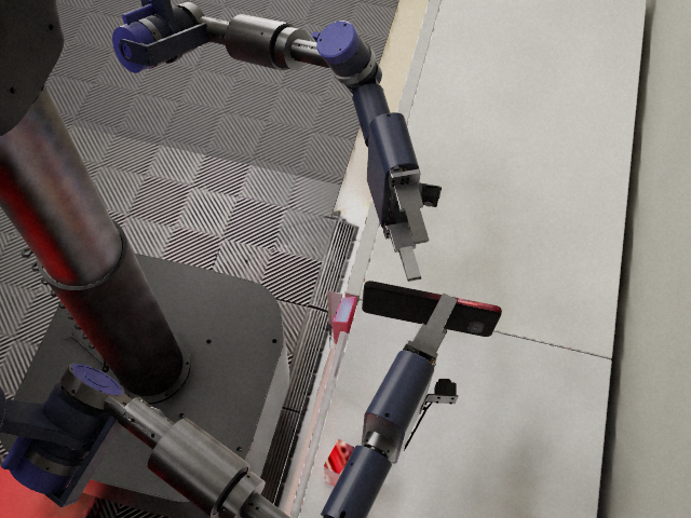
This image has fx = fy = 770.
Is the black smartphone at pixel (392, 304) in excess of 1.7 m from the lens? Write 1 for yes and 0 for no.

0

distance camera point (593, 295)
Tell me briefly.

About 1.21 m.

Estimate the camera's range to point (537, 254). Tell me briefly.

1.25 m or so.

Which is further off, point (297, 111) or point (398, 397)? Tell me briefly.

Probably point (297, 111).

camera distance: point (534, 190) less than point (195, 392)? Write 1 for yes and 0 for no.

1

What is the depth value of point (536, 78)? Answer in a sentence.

It's 1.43 m away.

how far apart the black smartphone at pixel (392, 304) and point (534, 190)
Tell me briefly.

Close to 0.48 m.

